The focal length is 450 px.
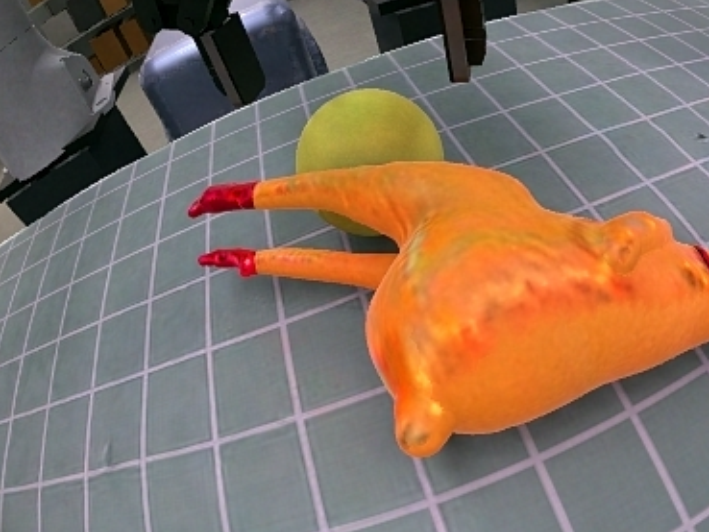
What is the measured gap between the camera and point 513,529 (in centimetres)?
12.2

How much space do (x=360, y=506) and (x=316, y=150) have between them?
13.5cm

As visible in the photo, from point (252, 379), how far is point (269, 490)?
50mm

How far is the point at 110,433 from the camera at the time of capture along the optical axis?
0.187 meters

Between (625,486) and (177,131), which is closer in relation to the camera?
(625,486)

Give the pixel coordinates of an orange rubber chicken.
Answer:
[479, 319]

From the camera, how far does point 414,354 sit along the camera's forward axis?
0.368 feet

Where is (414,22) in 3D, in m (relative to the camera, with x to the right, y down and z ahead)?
(0.059, -0.256, 0.422)

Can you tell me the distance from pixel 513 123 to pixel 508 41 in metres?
0.122

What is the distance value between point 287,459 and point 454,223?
0.107 metres

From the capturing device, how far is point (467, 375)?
0.345ft

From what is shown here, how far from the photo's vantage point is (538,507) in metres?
0.123

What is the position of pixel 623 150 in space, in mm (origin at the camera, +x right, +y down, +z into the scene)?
(145, -63, 209)

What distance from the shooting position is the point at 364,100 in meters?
0.175

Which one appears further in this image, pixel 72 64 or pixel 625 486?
pixel 72 64

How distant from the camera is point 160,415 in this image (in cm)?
18.6

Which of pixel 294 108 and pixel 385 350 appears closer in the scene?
pixel 385 350

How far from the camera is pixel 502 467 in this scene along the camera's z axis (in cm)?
13.6
